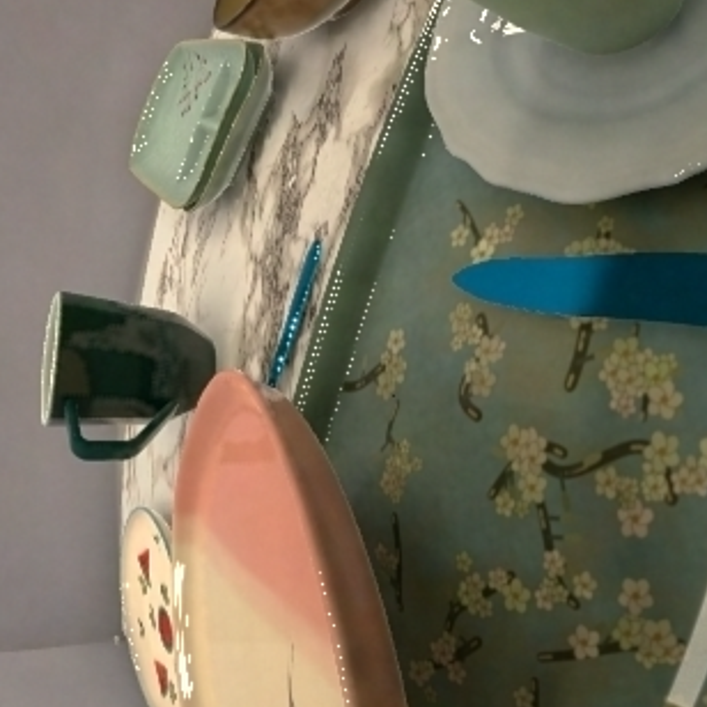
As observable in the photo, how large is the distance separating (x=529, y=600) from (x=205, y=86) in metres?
0.454

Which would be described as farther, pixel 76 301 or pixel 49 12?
pixel 49 12

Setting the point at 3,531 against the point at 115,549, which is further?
the point at 115,549

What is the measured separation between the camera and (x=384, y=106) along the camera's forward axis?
9.88 inches

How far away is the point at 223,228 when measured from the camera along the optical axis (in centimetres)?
38.8

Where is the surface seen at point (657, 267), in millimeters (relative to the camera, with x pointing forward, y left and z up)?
(127, -80, 26)

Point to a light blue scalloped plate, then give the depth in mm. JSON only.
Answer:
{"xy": [655, 134], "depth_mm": 115}

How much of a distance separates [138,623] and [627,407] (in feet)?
1.663

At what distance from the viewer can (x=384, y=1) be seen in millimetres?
271

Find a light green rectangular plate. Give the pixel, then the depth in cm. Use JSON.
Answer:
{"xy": [244, 118], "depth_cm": 33.8}

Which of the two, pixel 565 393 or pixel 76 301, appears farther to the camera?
pixel 76 301

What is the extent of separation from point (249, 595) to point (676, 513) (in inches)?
4.87

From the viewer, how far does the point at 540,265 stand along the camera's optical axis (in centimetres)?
15.8

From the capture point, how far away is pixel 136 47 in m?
0.529

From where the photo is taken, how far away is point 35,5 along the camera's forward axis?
449 millimetres

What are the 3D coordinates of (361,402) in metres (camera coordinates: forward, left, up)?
(0.223, -0.003, -0.020)

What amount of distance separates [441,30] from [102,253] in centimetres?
47.7

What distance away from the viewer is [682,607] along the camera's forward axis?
0.354 ft

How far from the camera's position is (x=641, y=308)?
12.9cm
